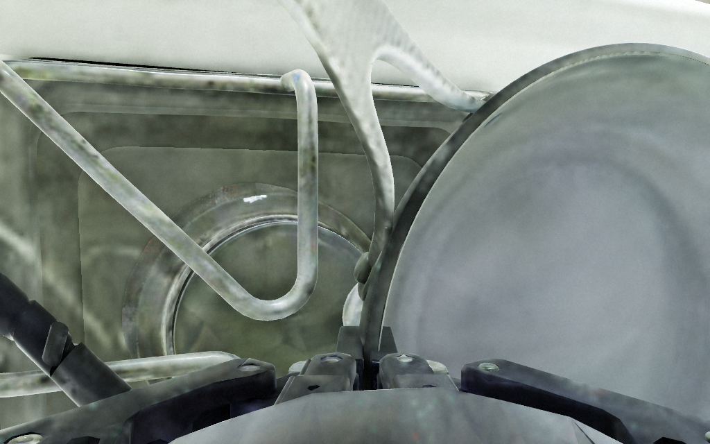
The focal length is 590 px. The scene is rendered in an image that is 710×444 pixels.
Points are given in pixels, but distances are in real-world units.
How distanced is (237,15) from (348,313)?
0.126 m

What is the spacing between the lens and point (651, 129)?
0.226 meters

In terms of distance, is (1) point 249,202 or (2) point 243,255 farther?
(1) point 249,202

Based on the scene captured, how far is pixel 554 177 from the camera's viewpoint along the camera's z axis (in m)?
0.223

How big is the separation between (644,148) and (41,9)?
0.765ft

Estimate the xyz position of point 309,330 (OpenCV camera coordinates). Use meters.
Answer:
(-0.019, 0.045, 0.244)

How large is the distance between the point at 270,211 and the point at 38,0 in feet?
0.382

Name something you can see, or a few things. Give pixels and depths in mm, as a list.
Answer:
- grate [66,132]: 180 mm

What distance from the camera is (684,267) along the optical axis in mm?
252

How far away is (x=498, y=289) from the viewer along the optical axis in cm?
21.6

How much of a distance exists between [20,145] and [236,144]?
0.272 feet

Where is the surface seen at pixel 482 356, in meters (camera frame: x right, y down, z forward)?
(0.047, 0.049, 0.216)

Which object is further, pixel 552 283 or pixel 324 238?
pixel 324 238

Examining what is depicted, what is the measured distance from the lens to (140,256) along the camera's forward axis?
0.244m

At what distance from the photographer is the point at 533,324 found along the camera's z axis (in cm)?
22.4

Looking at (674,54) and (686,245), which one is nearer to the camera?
(674,54)

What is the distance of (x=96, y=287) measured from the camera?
0.781 ft

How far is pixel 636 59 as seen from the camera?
0.609 ft
